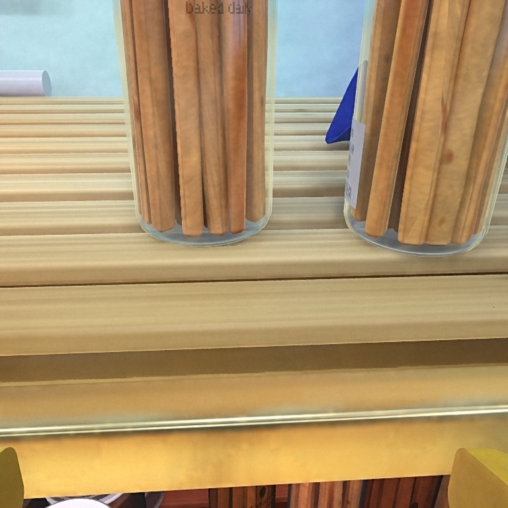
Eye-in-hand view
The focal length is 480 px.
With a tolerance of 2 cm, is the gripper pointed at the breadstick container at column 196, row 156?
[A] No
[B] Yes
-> [A]
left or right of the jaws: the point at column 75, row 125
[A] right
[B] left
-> [B]
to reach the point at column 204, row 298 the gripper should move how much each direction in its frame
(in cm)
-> Left: 1.0 cm / up: 0.3 cm / forward: 6.1 cm
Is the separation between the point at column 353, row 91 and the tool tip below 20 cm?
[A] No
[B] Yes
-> [A]
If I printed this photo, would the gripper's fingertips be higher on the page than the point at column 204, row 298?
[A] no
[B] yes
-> [A]
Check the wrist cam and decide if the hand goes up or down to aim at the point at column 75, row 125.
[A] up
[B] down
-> [A]
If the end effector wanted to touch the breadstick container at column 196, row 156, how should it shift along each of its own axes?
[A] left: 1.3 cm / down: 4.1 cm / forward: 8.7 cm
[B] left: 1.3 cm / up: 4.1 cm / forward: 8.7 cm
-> [B]
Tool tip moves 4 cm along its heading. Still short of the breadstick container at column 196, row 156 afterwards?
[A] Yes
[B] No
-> [A]
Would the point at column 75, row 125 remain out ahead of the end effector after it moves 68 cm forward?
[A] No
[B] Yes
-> [A]
